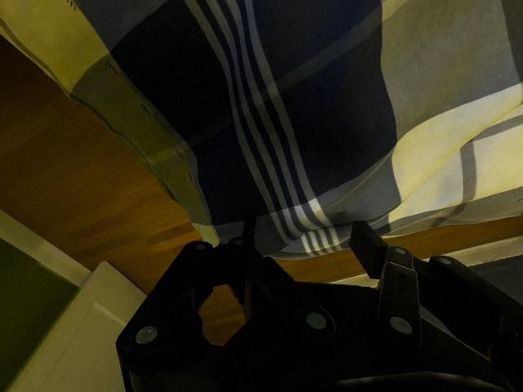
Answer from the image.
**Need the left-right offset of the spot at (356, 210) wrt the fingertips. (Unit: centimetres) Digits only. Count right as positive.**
+4.6

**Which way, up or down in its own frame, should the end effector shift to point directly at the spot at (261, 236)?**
down

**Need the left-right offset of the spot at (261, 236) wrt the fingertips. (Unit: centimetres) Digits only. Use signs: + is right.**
-3.0

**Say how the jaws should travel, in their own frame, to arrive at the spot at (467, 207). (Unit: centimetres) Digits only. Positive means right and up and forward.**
+18.1, -1.1, +6.6

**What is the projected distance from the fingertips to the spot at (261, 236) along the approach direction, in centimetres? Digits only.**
1.2

